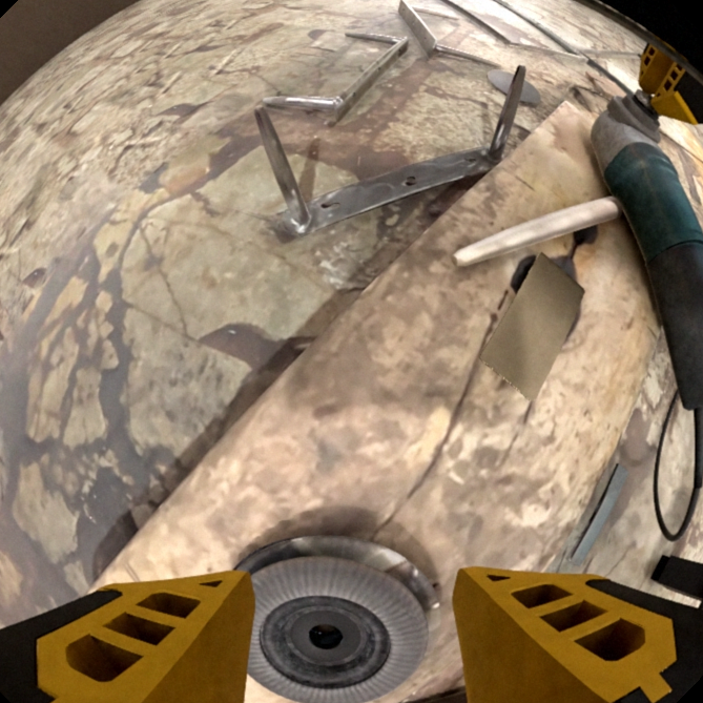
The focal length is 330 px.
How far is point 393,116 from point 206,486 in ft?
1.682

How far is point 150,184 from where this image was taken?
0.372m

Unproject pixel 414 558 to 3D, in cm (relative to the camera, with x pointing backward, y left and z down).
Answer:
(-13.9, -3.1, 10.1)

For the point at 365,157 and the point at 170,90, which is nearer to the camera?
the point at 365,157

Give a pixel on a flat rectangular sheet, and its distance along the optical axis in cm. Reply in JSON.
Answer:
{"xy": [535, 302], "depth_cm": 17.1}

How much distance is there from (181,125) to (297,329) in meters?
0.425

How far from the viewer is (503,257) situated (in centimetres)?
18.1

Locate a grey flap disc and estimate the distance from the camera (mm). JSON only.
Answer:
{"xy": [343, 600], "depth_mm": 113}

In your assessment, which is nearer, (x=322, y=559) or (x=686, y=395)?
(x=322, y=559)

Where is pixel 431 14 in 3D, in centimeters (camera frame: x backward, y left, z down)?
(-53.4, -21.9, -89.2)

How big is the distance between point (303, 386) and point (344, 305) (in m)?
0.177

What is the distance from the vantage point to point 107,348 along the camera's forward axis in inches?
12.42

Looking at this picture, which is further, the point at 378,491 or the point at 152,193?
the point at 152,193

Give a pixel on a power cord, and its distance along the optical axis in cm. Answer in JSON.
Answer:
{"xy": [665, 530], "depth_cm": 17.4}

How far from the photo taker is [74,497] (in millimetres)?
271

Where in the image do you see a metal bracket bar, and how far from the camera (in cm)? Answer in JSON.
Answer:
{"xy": [302, 223], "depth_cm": 33.9}

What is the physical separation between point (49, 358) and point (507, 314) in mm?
506

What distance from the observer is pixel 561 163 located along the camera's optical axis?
0.697 feet

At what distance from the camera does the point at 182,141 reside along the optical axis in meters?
0.394

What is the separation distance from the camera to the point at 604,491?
0.918 feet

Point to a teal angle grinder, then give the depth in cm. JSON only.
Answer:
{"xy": [681, 305], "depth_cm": 14.3}

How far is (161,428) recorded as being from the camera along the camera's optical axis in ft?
0.967
